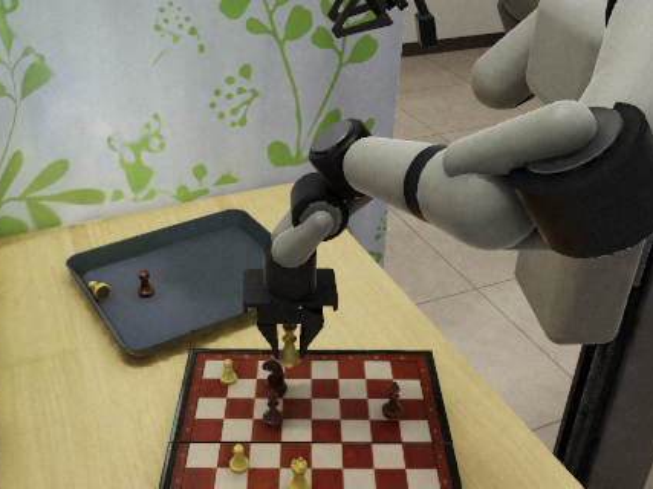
I'd like the distance from the camera to the yellow pawn at (242, 463).
A. 30 inches
B. 52 inches
A

Estimate the true distance between pixel (375, 365) and pixel (612, 433).
A. 15 inches
B. 9 inches
A

Guess how far pixel (370, 411) is from the lens.
A. 49 inches
B. 34 inches
B

Need depth of pixel (78, 333) from the camera.
A. 13 inches
B. 40 inches
C. 68 inches
D. 23 inches
B

How far from the camera would you say pixel (482, 277) is?
A. 200 inches
B. 98 inches
B

Estimate the camera's range to pixel (454, 327).
A. 23 inches
B. 56 inches
C. 36 inches
D. 88 inches
D

